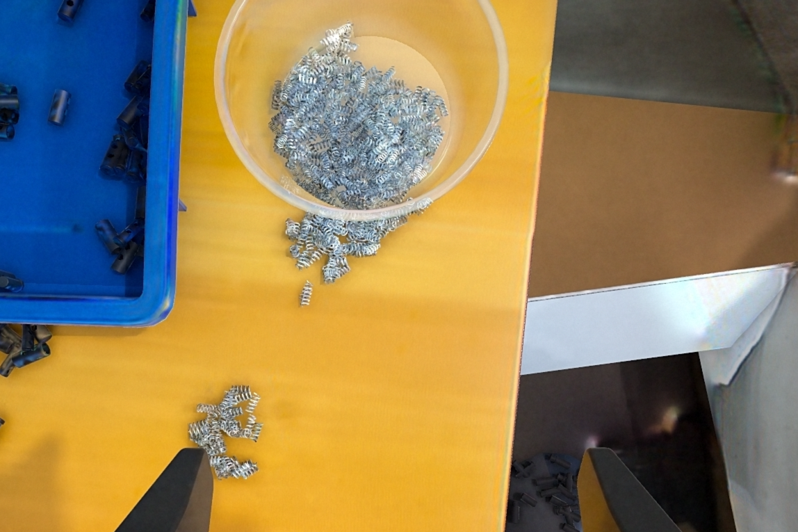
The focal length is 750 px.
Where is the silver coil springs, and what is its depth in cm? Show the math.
Position in the image: (302, 85)
Opposite edges: (290, 73), (420, 180)
Apparent size = √((420 − 290)² + (180 − 73)²) = 168 px
True size ≈ 8.9 cm
Depth = focal length × true size ÷ apparent size = 750 × 8.9 ÷ 168 = 39.7 cm
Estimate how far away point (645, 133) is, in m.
0.91
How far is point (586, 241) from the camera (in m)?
0.91
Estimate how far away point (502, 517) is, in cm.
39.8
